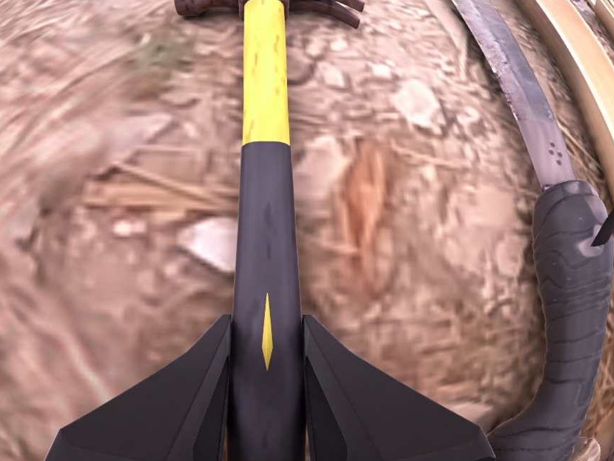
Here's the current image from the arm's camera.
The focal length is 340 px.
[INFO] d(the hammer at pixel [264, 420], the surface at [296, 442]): 0.013 m
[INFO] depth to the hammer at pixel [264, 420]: 0.092 m
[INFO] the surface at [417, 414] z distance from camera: 0.052 m
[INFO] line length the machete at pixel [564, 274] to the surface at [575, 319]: 0.020 m
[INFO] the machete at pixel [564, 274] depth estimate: 0.118 m
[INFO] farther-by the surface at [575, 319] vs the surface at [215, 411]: 0.021 m
